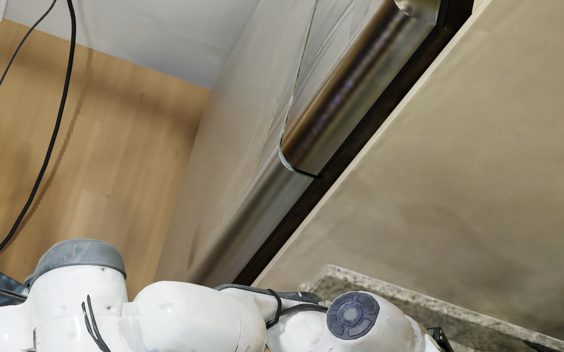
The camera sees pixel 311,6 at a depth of 7.9 ft.
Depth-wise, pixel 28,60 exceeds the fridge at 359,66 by 5.3 ft.
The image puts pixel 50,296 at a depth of 5.7 ft.
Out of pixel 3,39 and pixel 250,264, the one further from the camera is pixel 3,39.
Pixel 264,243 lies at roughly 8.3 ft from the camera.
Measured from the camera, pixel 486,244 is 7.4 ft away.
